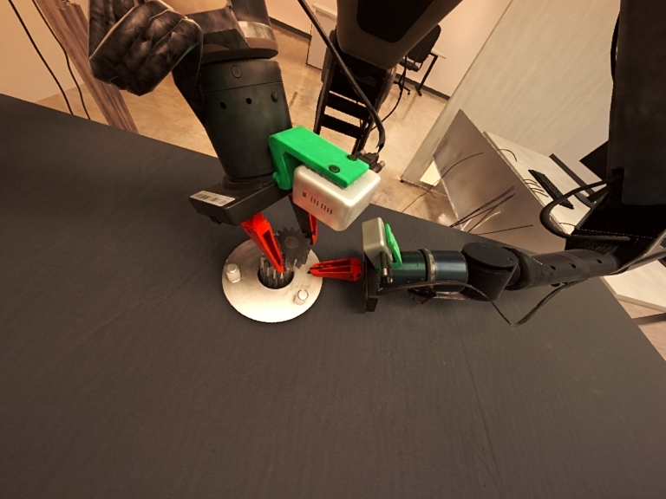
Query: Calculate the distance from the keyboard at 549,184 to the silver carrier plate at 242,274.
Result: roughly 192.4 centimetres
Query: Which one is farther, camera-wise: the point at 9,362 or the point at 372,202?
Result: the point at 372,202
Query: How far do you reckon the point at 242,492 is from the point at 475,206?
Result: roughly 163.2 centimetres
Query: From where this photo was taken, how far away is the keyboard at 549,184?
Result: roughly 129.4 centimetres
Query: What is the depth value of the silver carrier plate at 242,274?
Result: roughly 26.5 centimetres
